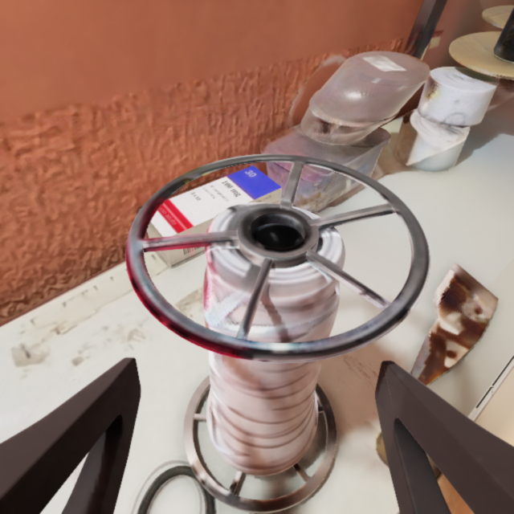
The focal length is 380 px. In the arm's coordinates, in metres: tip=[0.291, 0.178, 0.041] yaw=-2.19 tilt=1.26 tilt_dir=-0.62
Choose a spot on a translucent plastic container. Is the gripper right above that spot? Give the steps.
Translucent plastic container: at (364, 82)
Spot straight below the gripper: (257, 488)
Error right in the image ≈ 0.078 m
Error up in the image ≈ 0.242 m
Image right, in the arm's axes = (cos(yaw), sin(yaw)) = (cos(-2.19), sin(-2.19)) = (-0.580, -0.814)
Image up, in the arm's axes = (-sin(yaw), cos(yaw)) = (0.814, -0.580)
Move = error right × image right + error up × image up = 0.078 × (-0.580, -0.814) + 0.242 × (0.814, -0.580) = (0.152, -0.204) m
Target = tip + move = (0.291, 0.178) + (0.152, -0.204) = (0.443, -0.026) m
Distance to move = √(0.152² + (-0.204)²) = 0.254 m
Lined up (within 0.02 m)? 0.254 ≥ 0.02, so no
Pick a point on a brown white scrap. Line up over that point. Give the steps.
Brown white scrap: at (452, 301)
Spot straight below the gripper: (257, 488)
Error right in the image ≈ 0.138 m
Error up in the image ≈ 0.116 m
Image right, in the arm's axes = (cos(yaw), sin(yaw)) = (cos(-2.19), sin(-2.19)) = (-0.580, -0.814)
Image up, in the arm's axes = (-sin(yaw), cos(yaw)) = (0.814, -0.580)
Move = error right × image right + error up × image up = 0.138 × (-0.580, -0.814) + 0.116 × (0.814, -0.580) = (0.014, -0.180) m
Target = tip + move = (0.291, 0.178) + (0.014, -0.180) = (0.305, -0.002) m
Distance to move = √(0.014² + (-0.180)²) = 0.181 m
Already lined up (within 0.02 m)? 0.181 ≥ 0.02, so no
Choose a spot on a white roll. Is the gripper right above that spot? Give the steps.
White roll: at (424, 138)
Spot straight below the gripper: (257, 488)
Error right in the image ≈ 0.164 m
Error up in the image ≈ 0.299 m
Image right, in the arm's axes = (cos(yaw), sin(yaw)) = (cos(-2.19), sin(-2.19)) = (-0.580, -0.814)
Image up, in the arm's axes = (-sin(yaw), cos(yaw)) = (0.814, -0.580)
Move = error right × image right + error up × image up = 0.164 × (-0.580, -0.814) + 0.299 × (0.814, -0.580) = (0.148, -0.307) m
Target = tip + move = (0.291, 0.178) + (0.148, -0.307) = (0.439, -0.129) m
Distance to move = √(0.148² + (-0.307)²) = 0.341 m
Lined up (within 0.02 m)? 0.341 ≥ 0.02, so no
